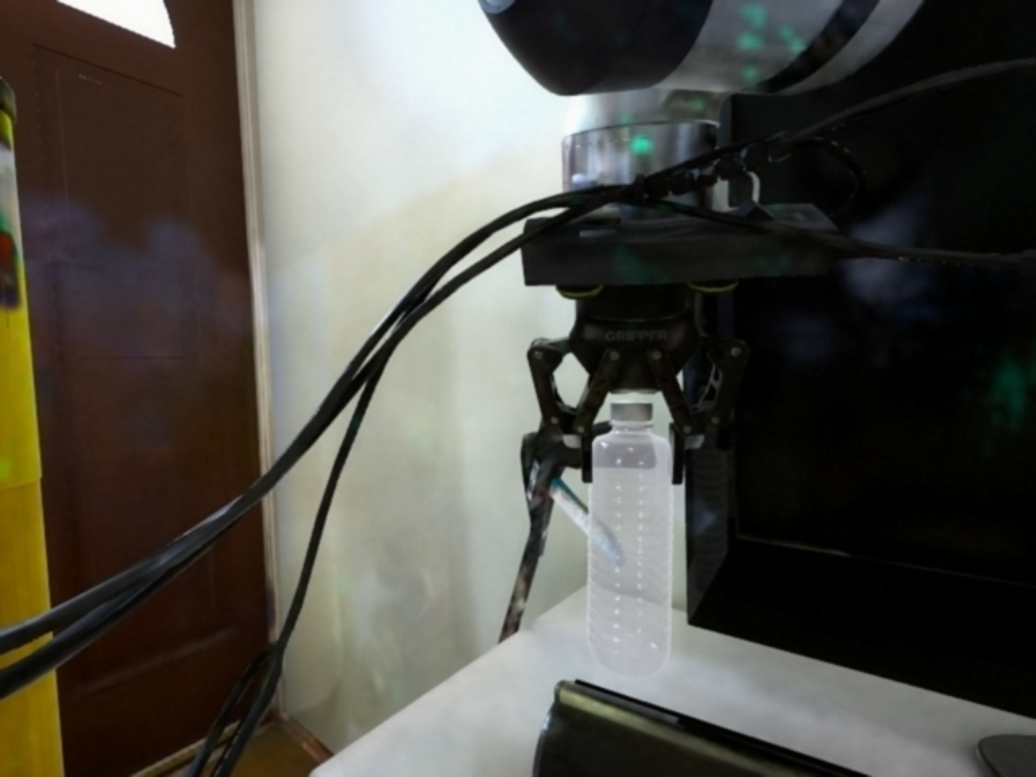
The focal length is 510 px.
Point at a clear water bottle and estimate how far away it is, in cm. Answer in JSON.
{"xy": [630, 503], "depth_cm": 34.1}
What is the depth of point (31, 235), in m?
0.955
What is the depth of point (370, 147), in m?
0.947
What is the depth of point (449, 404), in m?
0.840
